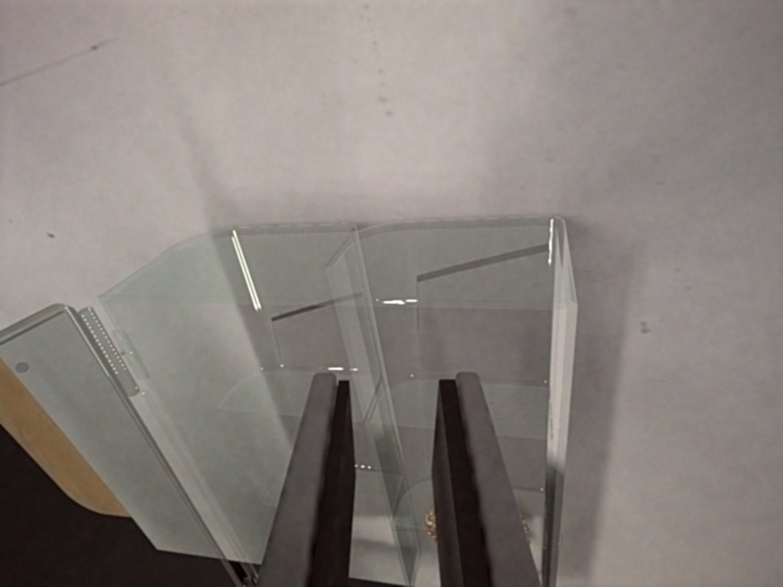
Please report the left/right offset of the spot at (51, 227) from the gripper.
left by 13.2 cm
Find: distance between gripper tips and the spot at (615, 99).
approximately 9.0 cm
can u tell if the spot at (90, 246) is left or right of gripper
left
